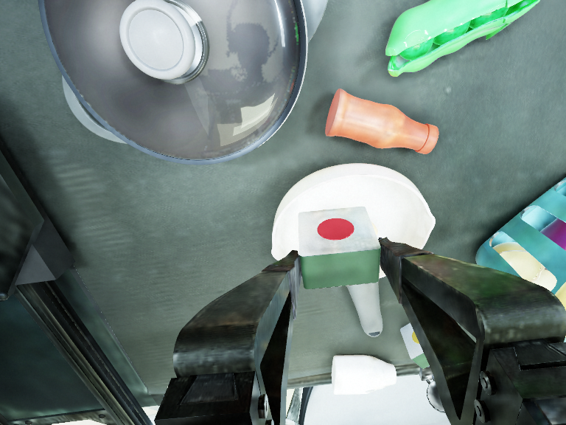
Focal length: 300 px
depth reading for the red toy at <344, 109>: 18.8 cm
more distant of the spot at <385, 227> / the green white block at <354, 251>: the spot at <385, 227>
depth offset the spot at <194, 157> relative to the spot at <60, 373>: -20.0 cm
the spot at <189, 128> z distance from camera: 15.5 cm
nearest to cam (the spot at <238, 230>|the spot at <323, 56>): the spot at <323, 56>
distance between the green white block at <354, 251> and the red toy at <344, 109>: 9.9 cm
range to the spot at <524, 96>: 20.3 cm
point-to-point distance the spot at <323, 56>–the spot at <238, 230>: 15.1 cm
